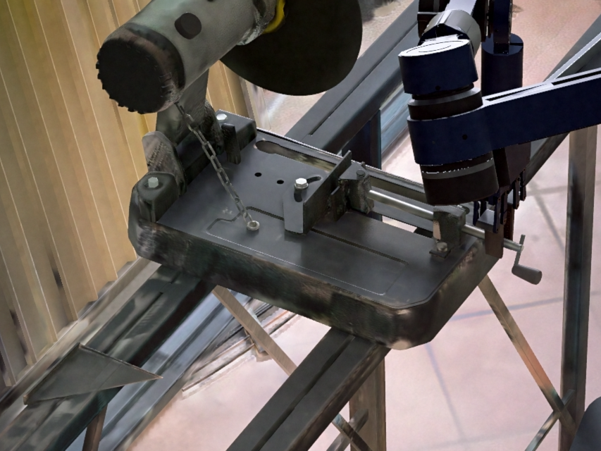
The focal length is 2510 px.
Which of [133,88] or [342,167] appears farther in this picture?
[342,167]

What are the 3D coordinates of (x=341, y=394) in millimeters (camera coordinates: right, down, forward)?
(48, 200, 2977)

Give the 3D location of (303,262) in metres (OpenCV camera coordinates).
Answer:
(0.003, 0.045, 3.070)

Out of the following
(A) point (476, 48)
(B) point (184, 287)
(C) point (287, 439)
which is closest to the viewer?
(A) point (476, 48)

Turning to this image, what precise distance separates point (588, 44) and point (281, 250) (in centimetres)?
65.8

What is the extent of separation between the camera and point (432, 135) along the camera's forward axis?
2481 millimetres

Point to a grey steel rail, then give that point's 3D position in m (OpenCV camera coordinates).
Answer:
[294, 414], at (-0.007, 0.221, 2.942)

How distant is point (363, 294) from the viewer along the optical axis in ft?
9.89

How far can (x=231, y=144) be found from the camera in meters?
3.21

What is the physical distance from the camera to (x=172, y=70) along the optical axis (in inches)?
115.50

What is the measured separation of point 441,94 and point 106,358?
28.47 inches

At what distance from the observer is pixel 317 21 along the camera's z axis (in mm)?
3082

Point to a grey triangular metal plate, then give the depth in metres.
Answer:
(92, 361), 3.024 metres

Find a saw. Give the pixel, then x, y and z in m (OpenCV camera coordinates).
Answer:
(312, 229), at (0.015, 0.005, 3.120)

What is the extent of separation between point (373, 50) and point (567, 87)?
1.02 meters

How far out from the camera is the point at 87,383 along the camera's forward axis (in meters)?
2.99

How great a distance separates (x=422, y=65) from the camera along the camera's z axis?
2.47 m

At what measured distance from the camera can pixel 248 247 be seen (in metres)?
3.10

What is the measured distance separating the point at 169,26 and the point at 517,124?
59.2 cm

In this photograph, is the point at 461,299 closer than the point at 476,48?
No
